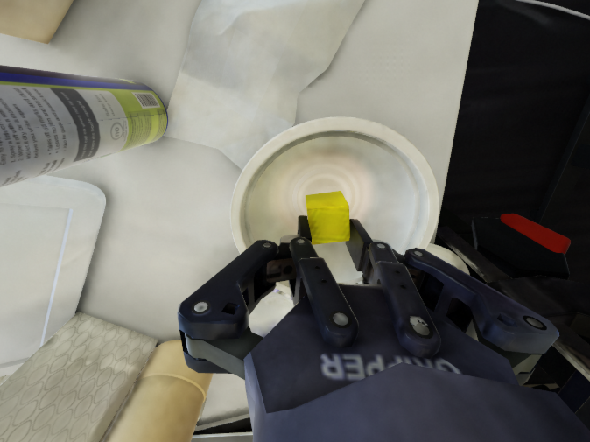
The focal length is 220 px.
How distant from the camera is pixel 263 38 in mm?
148

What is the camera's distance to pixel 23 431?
0.705 feet

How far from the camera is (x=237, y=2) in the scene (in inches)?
5.48

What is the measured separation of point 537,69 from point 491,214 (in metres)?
0.586

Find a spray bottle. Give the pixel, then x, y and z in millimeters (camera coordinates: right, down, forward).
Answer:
(41, 120), at (-108, -43, 91)

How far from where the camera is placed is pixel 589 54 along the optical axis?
0.770 m

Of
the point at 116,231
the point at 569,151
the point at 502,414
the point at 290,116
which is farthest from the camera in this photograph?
the point at 569,151

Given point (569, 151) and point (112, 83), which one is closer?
point (112, 83)

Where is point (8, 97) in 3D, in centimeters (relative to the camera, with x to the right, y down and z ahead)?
(-11.0, -4.8, 8.2)

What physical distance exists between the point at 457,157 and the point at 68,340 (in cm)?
123.7

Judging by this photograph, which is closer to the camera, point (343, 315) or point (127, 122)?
point (343, 315)

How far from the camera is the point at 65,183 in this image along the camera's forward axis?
0.186 m

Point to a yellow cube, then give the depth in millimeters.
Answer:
[322, 230], 163 millimeters

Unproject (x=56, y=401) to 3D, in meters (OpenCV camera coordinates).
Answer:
(-0.248, 0.186, 0.238)

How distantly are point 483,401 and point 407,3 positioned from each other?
0.220m

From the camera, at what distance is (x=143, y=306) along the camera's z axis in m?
0.299

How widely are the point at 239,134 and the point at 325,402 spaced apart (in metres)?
0.191

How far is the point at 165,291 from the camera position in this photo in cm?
28.5

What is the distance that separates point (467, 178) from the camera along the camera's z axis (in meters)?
0.987
